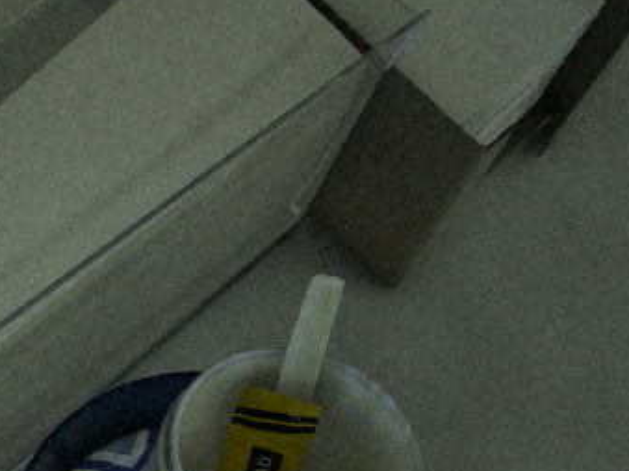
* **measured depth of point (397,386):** 113.3 cm
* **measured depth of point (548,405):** 115.4 cm
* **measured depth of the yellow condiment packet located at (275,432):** 91.3 cm
